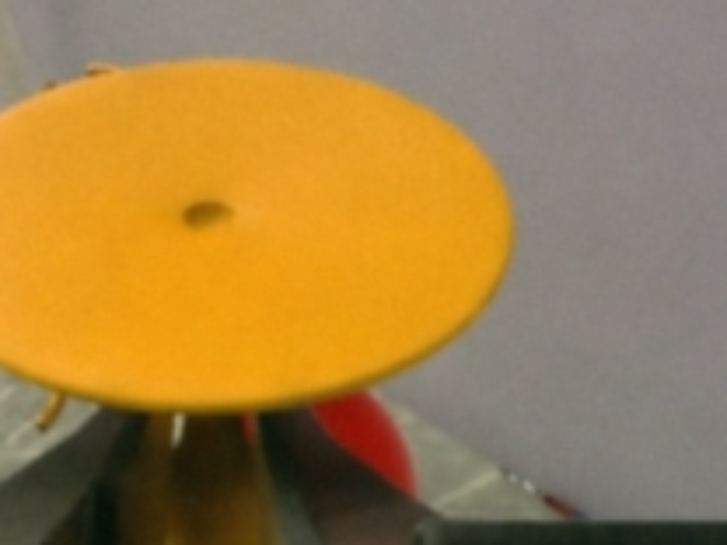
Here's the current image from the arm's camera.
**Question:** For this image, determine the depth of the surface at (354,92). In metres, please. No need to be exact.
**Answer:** Roughly 0.13 metres.

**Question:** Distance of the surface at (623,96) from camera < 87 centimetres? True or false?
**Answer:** true

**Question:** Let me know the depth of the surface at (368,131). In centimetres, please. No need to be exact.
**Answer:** Depth: 13 centimetres.

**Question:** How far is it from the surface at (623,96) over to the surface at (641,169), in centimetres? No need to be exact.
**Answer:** Somewhere around 3 centimetres.

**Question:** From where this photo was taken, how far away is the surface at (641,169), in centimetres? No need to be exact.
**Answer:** Close to 39 centimetres.

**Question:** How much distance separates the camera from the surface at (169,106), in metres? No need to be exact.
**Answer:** Estimated at 0.13 metres.

